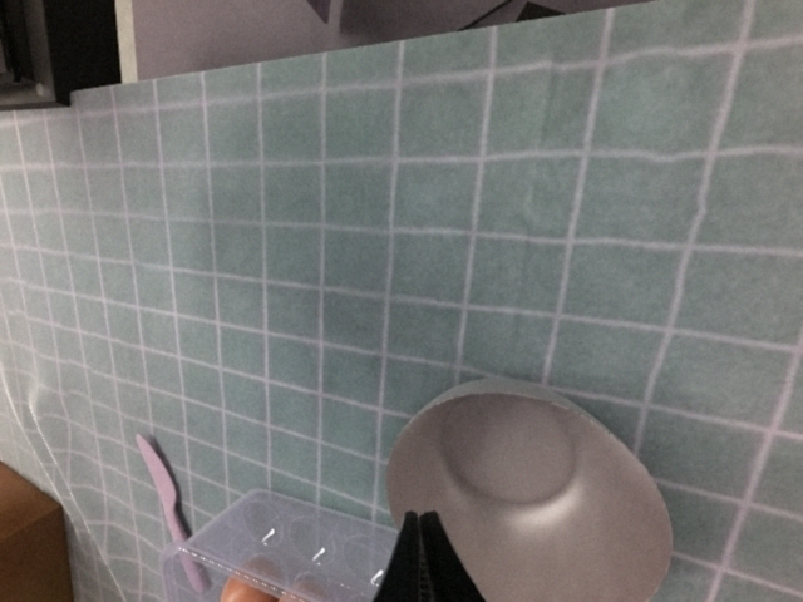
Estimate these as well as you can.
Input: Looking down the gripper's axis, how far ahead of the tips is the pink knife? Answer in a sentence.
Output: Depth-wise, along the approach, the pink knife lies in front of the fingers by 17.8 cm.
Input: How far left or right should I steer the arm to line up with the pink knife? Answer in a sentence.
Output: To line the gripper up with the pink knife, it needs to move 24.6 cm left.
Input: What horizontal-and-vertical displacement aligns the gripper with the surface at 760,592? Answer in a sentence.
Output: The lateral and vertical move bringing the gripper in line with the surface at 760,592 is 17.2 cm right and 6.1 cm down.
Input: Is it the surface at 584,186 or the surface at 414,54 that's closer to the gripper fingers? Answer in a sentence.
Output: Looking at the surface at 584,186 and the surface at 414,54, the one closer to the robot's fingers is the surface at 584,186.
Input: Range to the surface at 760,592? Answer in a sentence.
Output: The camera sees the surface at 760,592 at a depth of 14.2 cm.
